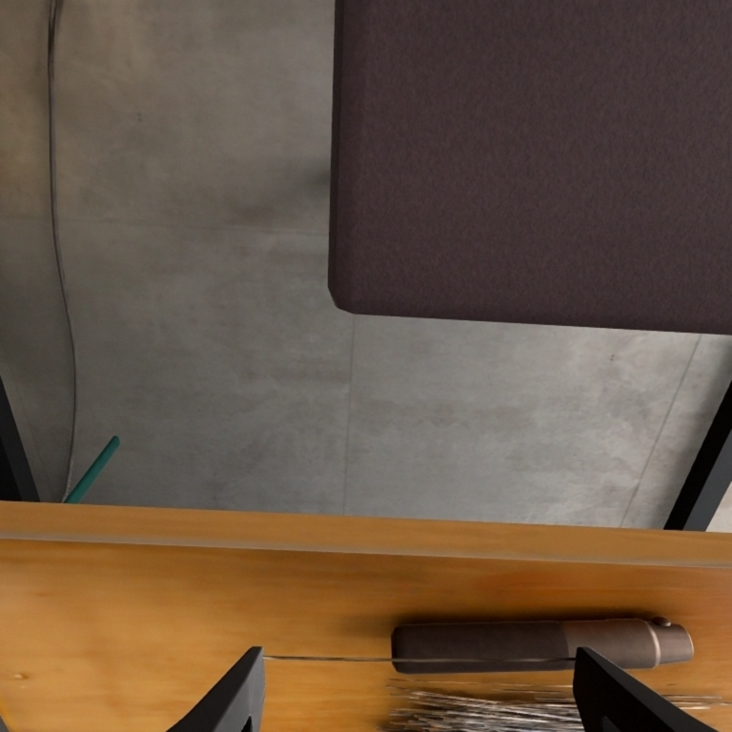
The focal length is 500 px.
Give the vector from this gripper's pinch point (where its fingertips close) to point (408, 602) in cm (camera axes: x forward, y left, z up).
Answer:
(2.9, 0.0, 0.3)

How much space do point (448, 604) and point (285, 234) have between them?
703 millimetres

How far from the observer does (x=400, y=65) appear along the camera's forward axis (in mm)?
248

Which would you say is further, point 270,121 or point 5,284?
point 5,284

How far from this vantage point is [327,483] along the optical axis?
1.02 m

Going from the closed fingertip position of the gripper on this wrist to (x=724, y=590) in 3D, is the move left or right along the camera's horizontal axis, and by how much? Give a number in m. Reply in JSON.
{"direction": "right", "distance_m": 0.097}

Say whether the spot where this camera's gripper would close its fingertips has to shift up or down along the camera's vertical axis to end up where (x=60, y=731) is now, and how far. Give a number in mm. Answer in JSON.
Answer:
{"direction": "down", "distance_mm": 62}

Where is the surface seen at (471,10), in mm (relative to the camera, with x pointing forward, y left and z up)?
(238, -50, 170)

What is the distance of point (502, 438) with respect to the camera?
966 millimetres

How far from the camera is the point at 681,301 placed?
12.08 inches

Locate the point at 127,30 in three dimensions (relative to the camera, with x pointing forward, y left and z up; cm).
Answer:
(65.7, 31.5, 44.4)

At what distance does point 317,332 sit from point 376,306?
557mm

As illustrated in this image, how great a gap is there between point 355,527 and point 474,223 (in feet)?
0.64

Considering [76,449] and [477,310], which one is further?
[76,449]

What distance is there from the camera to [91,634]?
16.3 cm

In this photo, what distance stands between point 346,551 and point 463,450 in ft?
2.83

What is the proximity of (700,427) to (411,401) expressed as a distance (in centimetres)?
56.0

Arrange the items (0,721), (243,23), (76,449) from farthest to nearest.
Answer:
(0,721), (76,449), (243,23)

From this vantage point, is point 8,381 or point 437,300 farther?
point 8,381

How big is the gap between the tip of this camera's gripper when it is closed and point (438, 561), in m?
0.03

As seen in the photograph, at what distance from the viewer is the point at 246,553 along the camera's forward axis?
0.15 metres

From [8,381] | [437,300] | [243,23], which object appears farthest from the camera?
[8,381]

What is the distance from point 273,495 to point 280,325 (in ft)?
1.25

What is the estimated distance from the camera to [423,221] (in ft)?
0.93

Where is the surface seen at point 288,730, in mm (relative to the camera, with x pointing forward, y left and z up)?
(190, 30, -139)

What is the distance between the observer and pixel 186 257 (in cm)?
79.9

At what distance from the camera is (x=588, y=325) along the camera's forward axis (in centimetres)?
31.9
